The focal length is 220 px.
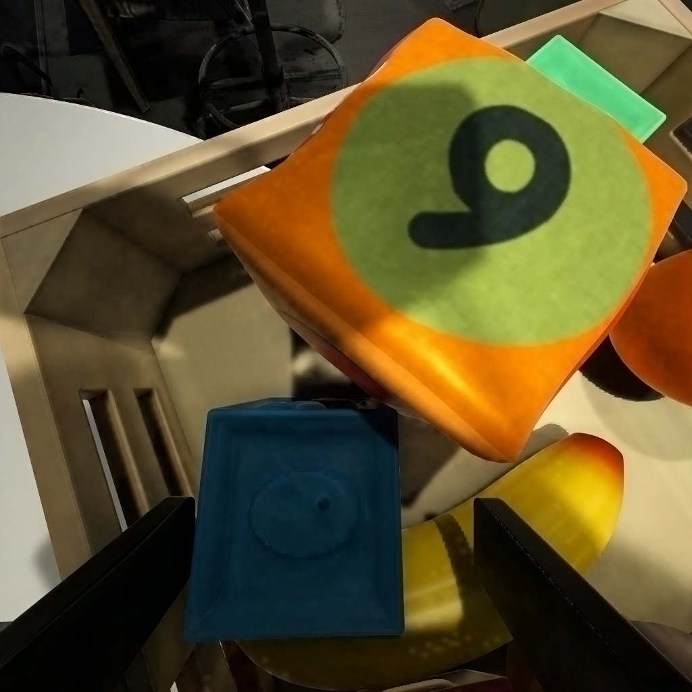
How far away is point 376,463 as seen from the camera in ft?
0.209

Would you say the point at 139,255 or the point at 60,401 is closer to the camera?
the point at 60,401

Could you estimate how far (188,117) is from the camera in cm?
104.3

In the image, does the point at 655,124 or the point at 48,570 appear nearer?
the point at 655,124

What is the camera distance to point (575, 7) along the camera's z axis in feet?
0.319

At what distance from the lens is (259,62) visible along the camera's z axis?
1.107 metres

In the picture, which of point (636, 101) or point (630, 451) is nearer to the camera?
point (636, 101)

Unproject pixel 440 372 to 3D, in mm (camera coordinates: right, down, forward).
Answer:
(16, 5, 38)

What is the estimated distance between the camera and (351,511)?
60 mm

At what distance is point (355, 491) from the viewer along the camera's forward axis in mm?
63

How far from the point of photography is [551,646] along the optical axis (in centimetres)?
3.9

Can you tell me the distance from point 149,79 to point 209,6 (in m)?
0.503

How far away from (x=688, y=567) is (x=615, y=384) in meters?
0.086

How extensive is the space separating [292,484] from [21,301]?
10.5 centimetres

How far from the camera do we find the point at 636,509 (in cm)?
10.8

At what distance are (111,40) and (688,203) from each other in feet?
5.476

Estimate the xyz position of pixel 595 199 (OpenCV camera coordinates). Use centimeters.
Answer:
(5.0, -2.9, 4.5)
